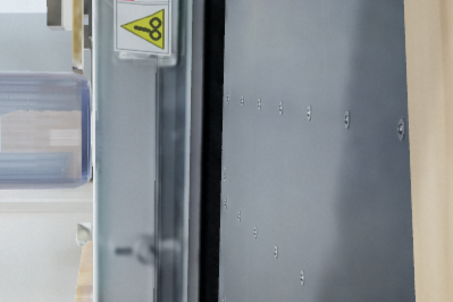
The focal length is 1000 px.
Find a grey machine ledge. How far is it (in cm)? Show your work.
Location: (156, 86)
Opposite edges: (93, 211), (220, 211)
Size in the image = 220 − 93 = 127 px
Actual size ≈ 10.7 cm
Distance = focal length × actual size ÷ size in the image = 1000 × 10.7 ÷ 127 = 84.3 cm
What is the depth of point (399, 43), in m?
0.347
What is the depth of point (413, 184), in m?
0.305
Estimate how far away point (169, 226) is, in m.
0.832
